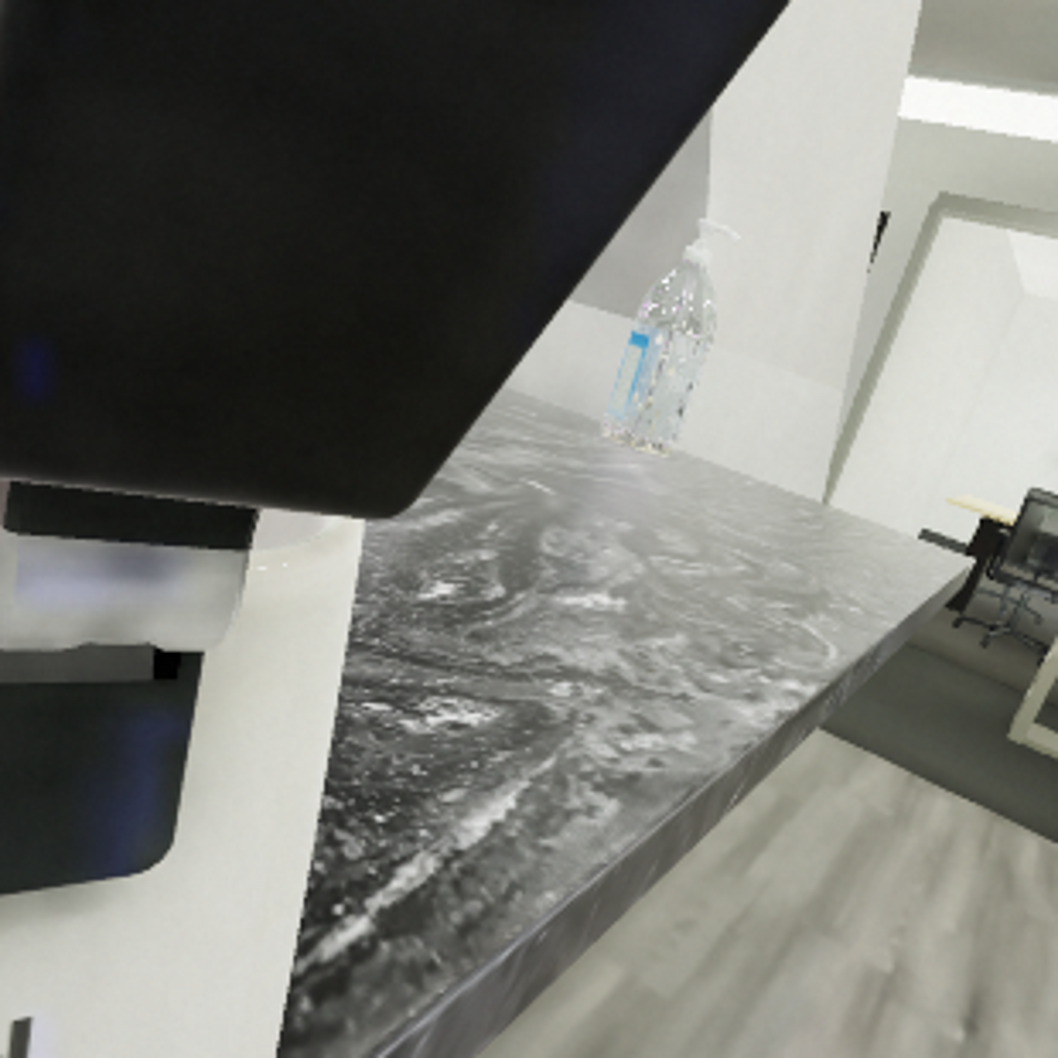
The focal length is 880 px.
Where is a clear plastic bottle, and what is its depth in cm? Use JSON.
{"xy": [677, 336], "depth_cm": 114.8}
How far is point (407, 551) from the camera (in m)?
0.47
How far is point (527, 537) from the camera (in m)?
0.58
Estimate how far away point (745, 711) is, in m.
0.40
